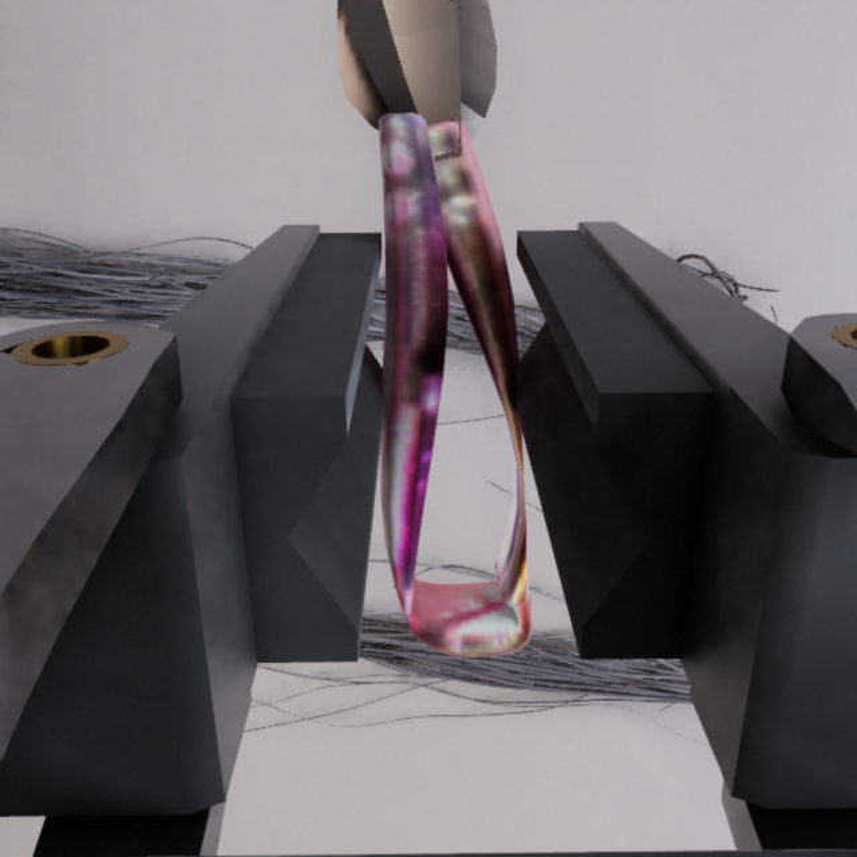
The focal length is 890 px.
- Operator check: point (x=813, y=76) left or right of TCP?
- right
- Quick one: is point (x=91, y=97) leftward of the tool tip? Return a boolean.
- true
- Does point (x=805, y=188) lie left or right of the jaws?
- right
